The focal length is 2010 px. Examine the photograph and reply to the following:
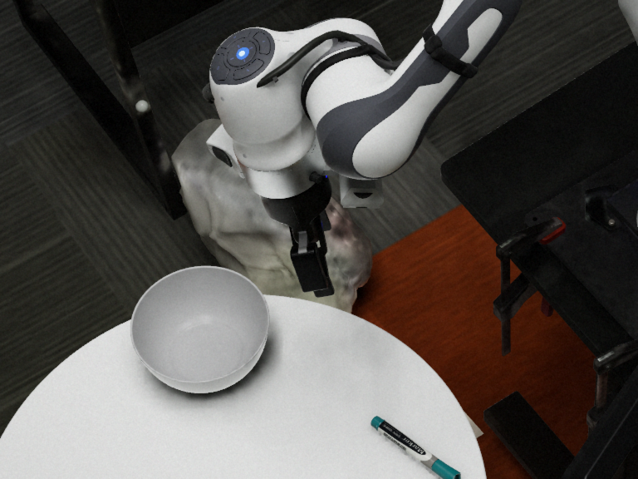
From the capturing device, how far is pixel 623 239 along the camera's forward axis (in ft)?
8.26

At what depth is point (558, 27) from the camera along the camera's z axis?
3736 millimetres

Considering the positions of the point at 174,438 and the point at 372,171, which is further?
the point at 174,438

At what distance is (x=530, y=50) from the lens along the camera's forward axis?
12.167ft

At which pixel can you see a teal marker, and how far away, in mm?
[395,436], 2382 mm

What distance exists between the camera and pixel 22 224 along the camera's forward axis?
11.689 ft

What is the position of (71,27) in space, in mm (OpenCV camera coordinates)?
(-473, -403, 3834)

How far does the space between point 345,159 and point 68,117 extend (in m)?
1.83

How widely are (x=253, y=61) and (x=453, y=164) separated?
71.8 cm

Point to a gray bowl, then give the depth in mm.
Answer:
(191,332), 2506 mm

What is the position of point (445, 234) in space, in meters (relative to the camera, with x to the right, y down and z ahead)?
(0.219, -0.008, 3.475)

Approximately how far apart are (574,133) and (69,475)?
2.622 feet

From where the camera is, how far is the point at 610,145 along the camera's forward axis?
8.627ft

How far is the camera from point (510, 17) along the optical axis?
1.92 meters

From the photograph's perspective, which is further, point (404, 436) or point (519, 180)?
point (519, 180)

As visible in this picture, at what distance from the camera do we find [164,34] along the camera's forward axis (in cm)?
380.5

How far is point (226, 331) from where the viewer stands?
8.209ft

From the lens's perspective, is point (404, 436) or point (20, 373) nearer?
point (404, 436)

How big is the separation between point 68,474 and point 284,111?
0.64 meters
